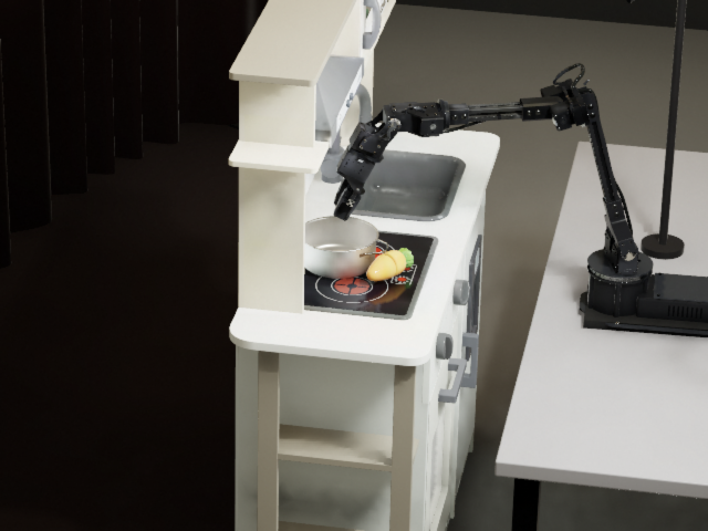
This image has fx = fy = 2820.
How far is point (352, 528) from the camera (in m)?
4.22
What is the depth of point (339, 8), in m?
4.07
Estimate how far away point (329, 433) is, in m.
4.14
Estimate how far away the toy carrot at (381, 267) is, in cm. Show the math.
Actual size: about 4.2 cm
Opposite edges: (368, 267), (395, 267)
Size in the image = 395 - 368 = 27 px
Distance from the camera = focal length * actual size / size in the image = 2820 * 4.2 / 27 = 438.7 cm
